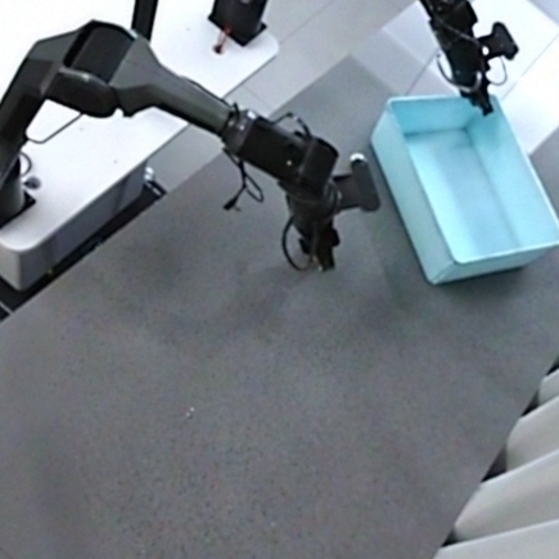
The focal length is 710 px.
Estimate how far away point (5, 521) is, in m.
0.84
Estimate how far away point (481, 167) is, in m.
1.36
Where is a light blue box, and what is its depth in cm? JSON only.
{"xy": [497, 203], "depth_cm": 133.8}
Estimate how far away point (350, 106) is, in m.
1.31
